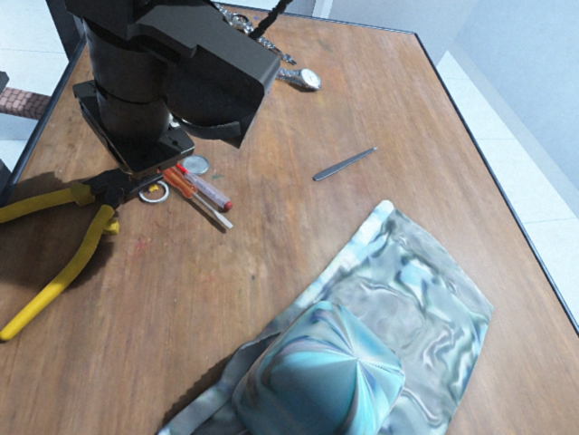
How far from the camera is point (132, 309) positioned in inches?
13.29

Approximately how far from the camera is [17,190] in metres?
0.381

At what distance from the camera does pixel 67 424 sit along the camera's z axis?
0.911 feet

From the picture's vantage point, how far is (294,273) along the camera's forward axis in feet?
1.308

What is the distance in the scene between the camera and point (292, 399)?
22.6 centimetres

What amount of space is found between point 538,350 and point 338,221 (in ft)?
0.991

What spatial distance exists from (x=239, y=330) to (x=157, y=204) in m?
0.190

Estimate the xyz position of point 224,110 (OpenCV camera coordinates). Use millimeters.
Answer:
(-44, -73, 221)

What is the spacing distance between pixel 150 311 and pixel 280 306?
0.141m

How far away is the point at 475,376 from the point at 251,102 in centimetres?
39.2

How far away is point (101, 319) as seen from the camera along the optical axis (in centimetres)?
32.7

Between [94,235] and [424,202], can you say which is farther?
[424,202]

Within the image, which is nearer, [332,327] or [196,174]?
[332,327]

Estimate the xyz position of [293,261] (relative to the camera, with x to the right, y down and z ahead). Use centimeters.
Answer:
(0.5, 5.6, 40.7)

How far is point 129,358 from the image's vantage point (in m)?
0.314

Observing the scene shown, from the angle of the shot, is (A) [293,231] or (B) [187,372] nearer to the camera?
(B) [187,372]

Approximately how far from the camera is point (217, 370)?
1.063ft
